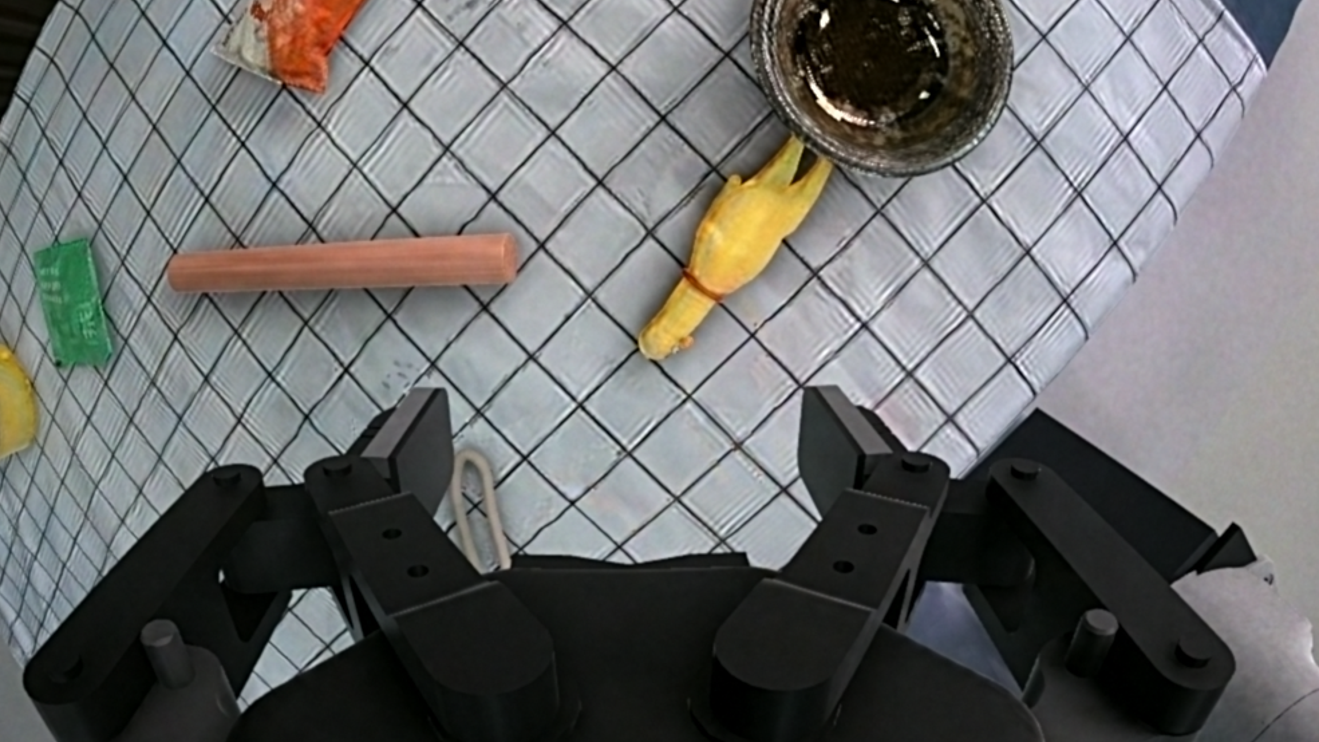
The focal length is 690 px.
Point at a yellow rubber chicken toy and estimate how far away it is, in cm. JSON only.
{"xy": [723, 239], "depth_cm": 32.6}
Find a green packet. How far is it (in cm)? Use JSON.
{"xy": [62, 311], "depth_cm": 39.7}
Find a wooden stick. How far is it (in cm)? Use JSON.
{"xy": [210, 269], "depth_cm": 36.6}
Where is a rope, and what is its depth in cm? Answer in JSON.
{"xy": [484, 465], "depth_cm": 37.9}
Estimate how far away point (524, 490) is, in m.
0.385
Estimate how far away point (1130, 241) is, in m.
0.329
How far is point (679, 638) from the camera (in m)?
0.068
